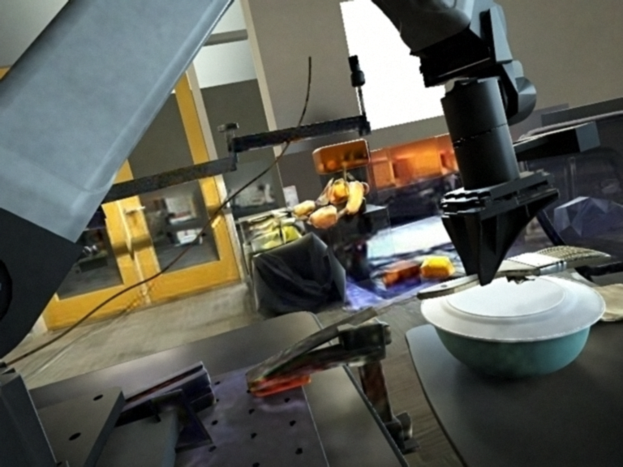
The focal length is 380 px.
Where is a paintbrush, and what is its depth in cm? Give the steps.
Location: (574, 259)
Endpoints: (494, 276), (592, 249)
Span in pixels = √((592 − 494)² + (276 − 249)²) = 102 px
Physical span ≈ 11.7 cm
Depth = focal length × physical span / span in pixels = 380 × 11.7 / 102 = 43.6 cm
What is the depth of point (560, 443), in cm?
32.8
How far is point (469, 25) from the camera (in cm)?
34.1
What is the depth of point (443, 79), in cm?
40.5
